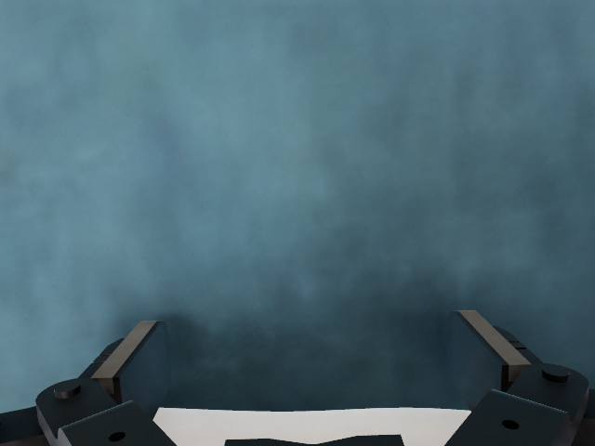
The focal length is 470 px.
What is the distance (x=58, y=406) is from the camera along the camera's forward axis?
0.301ft

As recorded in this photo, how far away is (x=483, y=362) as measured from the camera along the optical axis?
114 millimetres

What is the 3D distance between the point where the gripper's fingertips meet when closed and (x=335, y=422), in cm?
2.9

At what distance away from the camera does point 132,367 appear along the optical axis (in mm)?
112

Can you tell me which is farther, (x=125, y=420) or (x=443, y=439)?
(x=443, y=439)

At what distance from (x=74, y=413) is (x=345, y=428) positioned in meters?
0.07

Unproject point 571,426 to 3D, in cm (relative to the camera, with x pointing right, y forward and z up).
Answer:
(4.7, 8.0, -3.5)

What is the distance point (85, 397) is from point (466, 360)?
0.309ft

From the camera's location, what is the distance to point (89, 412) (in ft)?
0.29

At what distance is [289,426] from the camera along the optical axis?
12.5cm

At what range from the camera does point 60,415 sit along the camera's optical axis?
0.09 meters

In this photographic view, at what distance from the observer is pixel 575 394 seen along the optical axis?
89 mm

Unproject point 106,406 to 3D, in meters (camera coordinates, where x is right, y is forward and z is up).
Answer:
(-0.037, 0.091, -0.036)

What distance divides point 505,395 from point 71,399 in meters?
0.08

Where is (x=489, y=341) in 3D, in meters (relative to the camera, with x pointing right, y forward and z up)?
(0.048, 0.116, -0.029)

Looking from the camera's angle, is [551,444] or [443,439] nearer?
[551,444]

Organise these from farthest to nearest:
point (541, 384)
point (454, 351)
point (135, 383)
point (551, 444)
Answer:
point (454, 351) → point (135, 383) → point (541, 384) → point (551, 444)

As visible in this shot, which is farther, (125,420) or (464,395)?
(464,395)

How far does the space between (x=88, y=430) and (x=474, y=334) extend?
9.1 cm

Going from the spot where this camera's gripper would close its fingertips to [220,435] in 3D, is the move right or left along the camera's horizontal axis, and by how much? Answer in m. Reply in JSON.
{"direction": "left", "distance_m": 0.023}

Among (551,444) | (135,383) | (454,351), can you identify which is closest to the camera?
(551,444)

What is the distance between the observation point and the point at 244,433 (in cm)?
12.1

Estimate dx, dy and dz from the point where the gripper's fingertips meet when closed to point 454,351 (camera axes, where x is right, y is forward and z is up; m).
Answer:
(0.043, -0.012, -0.001)

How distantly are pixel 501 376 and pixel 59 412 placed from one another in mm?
93

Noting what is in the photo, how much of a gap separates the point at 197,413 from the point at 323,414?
3.6 centimetres

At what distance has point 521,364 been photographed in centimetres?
10.4
